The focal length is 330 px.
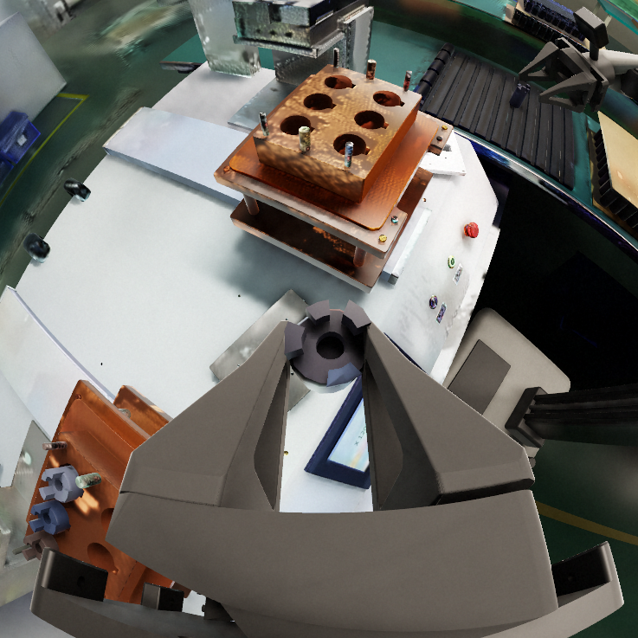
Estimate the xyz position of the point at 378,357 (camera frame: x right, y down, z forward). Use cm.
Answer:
(1.6, 1.0, 8.6)

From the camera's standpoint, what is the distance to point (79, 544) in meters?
0.176

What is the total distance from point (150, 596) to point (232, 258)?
1.383 feet

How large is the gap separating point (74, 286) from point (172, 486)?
55.8 cm

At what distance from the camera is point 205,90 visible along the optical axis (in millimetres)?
544

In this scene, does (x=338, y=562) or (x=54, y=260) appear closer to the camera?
(x=338, y=562)

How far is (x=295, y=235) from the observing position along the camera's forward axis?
38.8cm

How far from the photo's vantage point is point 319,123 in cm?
26.6

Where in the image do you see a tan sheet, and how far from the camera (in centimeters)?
[629,170], 42.4 centimeters

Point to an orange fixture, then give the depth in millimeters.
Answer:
(360,142), 267 millimeters

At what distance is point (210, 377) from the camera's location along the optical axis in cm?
40.0

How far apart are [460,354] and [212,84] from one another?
3.287ft

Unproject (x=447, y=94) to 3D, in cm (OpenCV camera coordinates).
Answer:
(27.0, -47.3, 54.3)

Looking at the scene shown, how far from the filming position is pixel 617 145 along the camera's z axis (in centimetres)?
44.3

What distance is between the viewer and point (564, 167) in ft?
1.613

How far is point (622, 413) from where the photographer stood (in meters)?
0.437

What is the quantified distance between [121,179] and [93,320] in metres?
0.268

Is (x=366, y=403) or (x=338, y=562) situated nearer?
(x=338, y=562)

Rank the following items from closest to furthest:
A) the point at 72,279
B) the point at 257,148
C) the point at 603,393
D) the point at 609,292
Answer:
the point at 257,148, the point at 72,279, the point at 603,393, the point at 609,292
